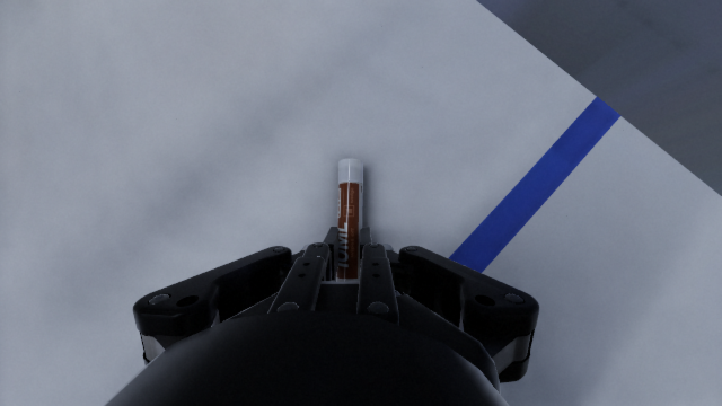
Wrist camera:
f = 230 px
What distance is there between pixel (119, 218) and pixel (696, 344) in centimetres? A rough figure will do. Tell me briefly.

Roughly 42 centimeters.

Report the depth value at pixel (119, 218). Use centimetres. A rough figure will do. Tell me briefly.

Roughly 17 centimeters from the viewpoint.

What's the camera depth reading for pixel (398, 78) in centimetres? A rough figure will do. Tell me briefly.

Looks like 19 centimeters.

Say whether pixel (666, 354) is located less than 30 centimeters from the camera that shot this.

yes

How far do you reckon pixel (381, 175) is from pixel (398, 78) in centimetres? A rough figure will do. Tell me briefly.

8 centimeters or so.

